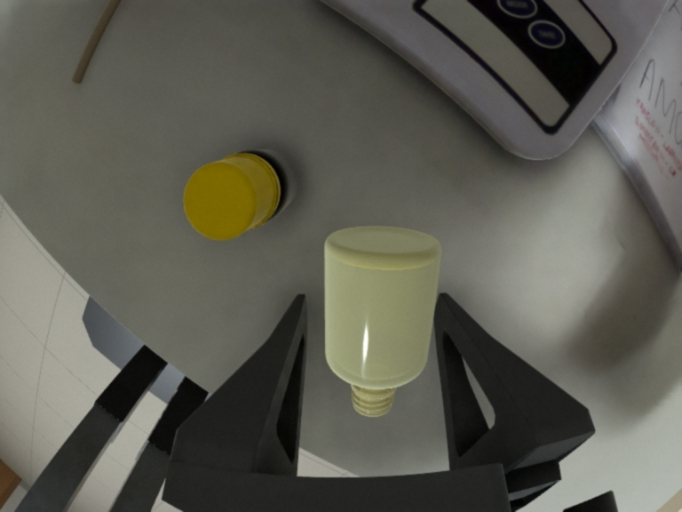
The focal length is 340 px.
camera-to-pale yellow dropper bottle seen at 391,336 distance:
10.3 centimetres.
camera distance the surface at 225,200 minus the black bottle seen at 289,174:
-3.3 centimetres.
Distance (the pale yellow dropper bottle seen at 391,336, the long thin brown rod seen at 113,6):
17.8 centimetres.
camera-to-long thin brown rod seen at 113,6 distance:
9.5 centimetres.
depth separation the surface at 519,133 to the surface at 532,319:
4.0 centimetres.
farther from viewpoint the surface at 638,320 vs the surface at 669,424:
The surface at 669,424.
